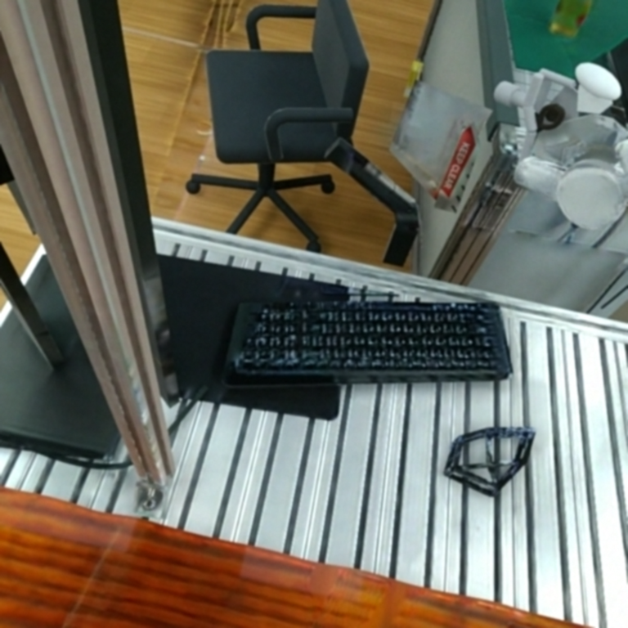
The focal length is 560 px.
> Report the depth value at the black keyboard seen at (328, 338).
About 74.5 cm
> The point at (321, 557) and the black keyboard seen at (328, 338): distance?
About 26.8 cm
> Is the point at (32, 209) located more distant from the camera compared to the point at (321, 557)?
No
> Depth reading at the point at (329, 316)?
About 76.6 cm
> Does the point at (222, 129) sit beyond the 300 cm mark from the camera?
No
